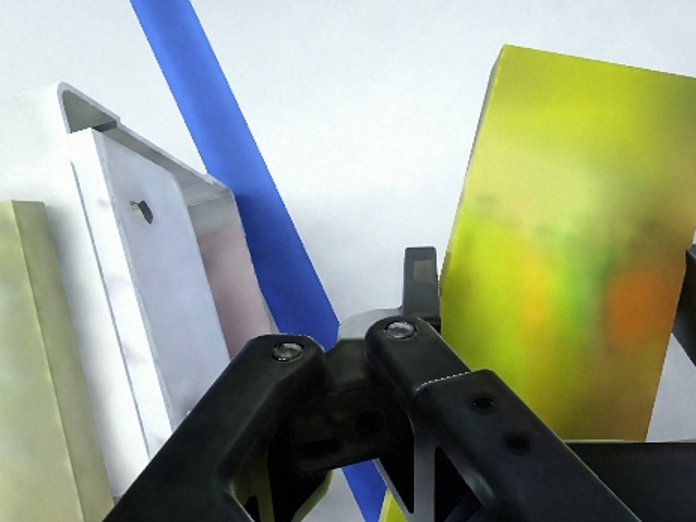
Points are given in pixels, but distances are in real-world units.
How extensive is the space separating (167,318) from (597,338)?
3.88 inches

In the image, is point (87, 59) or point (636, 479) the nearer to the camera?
point (636, 479)

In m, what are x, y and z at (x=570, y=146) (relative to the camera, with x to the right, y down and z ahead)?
(0.050, -0.026, 0.158)

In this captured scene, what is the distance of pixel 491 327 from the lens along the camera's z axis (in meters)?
0.159

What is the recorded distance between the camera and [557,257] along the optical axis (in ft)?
0.516

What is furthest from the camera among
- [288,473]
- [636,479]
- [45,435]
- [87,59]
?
[87,59]

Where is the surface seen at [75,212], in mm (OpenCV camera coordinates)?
(-58, -11, 160)

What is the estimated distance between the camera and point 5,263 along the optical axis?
0.150 m

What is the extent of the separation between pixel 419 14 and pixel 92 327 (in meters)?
0.200

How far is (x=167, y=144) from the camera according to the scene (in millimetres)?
307

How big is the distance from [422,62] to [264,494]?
0.228 m

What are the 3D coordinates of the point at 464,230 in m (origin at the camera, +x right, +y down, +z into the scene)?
(0.026, -0.007, 0.161)

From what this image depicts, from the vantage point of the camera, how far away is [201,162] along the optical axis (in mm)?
305

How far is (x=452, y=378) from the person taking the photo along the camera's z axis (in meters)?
0.099

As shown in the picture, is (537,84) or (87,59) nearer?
(537,84)

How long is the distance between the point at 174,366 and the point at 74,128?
0.238 feet

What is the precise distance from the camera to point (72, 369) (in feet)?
0.504

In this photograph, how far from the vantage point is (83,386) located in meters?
0.155

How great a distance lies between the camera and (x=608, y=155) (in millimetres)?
156

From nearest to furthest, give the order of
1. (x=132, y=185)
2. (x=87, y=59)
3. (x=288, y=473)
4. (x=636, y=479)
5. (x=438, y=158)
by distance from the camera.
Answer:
(x=636, y=479) < (x=288, y=473) < (x=132, y=185) < (x=438, y=158) < (x=87, y=59)

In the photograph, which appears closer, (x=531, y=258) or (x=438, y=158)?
(x=531, y=258)

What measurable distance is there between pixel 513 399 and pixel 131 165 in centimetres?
12.1

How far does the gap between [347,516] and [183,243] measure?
0.142m
